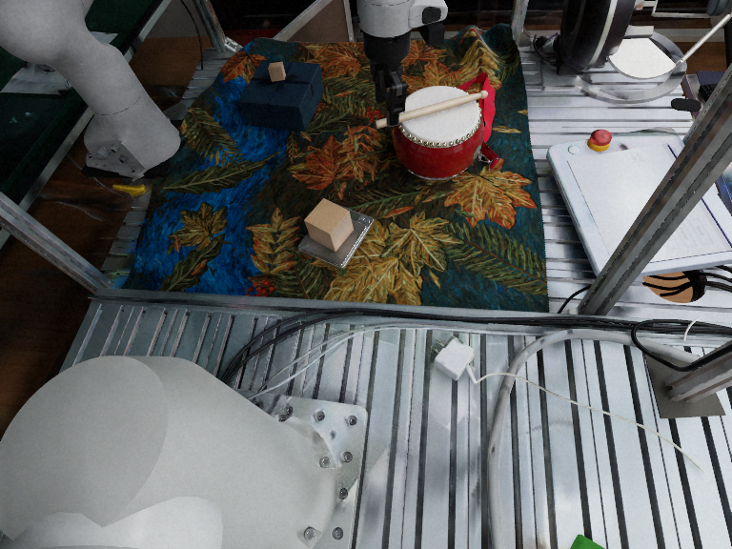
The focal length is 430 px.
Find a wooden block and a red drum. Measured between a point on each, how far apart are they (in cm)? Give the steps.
Wooden block: pixel (318, 223), depth: about 78.4 cm
Red drum: pixel (435, 145), depth: about 81.3 cm
Offset in the image plane: about 26.1 cm
Depth offset = 81.3 - 78.4 = 2.9 cm
Distance = sqrt(offset in the image plane^2 + depth offset^2) = sqrt(26.1^2 + 2.9^2) = 26.3 cm
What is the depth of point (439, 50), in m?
1.11
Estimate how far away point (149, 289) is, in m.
0.84
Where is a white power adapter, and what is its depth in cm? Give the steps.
Pixel: (451, 360)
Opposite edges: (447, 374), (466, 344)
Apparent size = sqrt((466 - 447)^2 + (374 - 344)^2) = 36 px
Actual size: about 5.1 cm
Depth = focal length * actual size / apparent size = 430 * 5.1 / 36 = 60.9 cm
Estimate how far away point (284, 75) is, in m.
0.99
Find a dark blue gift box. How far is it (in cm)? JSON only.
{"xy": [276, 122], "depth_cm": 101.3}
